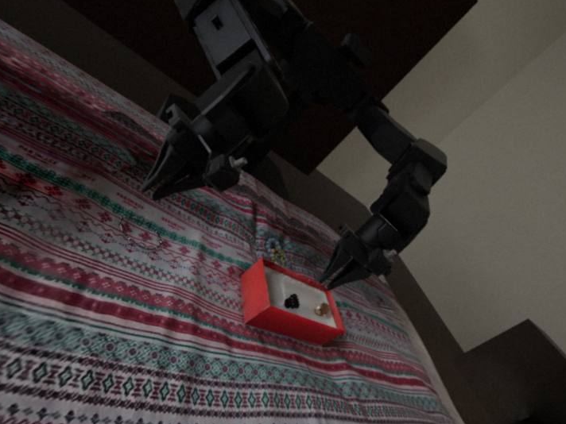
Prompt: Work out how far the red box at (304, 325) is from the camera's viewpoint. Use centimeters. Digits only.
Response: 47.7

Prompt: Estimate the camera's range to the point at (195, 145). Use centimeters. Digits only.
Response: 32.7

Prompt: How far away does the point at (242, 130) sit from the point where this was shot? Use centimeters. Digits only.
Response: 33.4

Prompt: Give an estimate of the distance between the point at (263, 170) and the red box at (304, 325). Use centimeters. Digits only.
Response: 92.8

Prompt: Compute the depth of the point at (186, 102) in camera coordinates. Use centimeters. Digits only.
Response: 124.6

